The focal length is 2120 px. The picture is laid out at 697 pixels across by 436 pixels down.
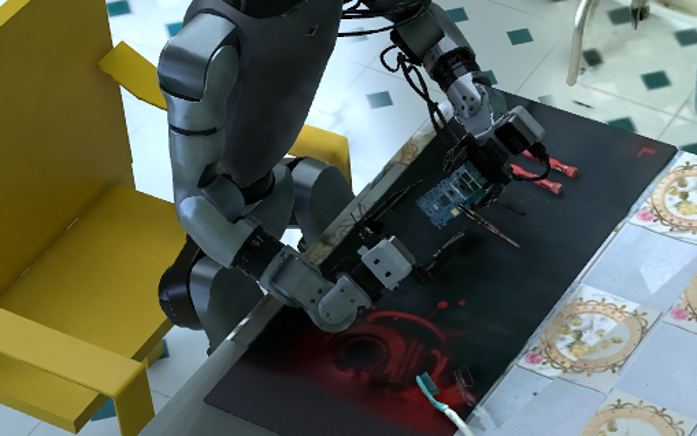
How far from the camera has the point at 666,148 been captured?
285.9cm

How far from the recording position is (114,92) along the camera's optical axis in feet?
10.691

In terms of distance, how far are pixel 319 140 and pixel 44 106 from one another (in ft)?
1.332

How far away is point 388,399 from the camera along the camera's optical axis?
2.538 meters

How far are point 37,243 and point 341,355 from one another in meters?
0.762

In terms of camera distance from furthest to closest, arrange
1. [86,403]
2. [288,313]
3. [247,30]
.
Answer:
[86,403]
[288,313]
[247,30]

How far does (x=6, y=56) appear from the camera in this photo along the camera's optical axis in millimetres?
2985

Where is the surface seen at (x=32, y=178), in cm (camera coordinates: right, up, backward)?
(-46.6, 5.8, -313.1)

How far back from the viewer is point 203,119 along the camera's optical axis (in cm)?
245.7

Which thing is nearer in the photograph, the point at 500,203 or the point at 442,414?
the point at 442,414

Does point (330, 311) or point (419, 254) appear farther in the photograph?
point (419, 254)

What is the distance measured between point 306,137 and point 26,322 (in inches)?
20.40

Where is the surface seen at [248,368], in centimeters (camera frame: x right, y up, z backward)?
(-12.2, -18.3, -259.4)

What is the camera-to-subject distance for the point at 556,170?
284.0 cm

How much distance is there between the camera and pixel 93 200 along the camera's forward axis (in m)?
3.297

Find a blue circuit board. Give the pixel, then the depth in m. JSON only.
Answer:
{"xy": [464, 183], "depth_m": 2.515}

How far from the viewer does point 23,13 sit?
2.992 meters

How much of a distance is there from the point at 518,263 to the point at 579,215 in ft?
0.400
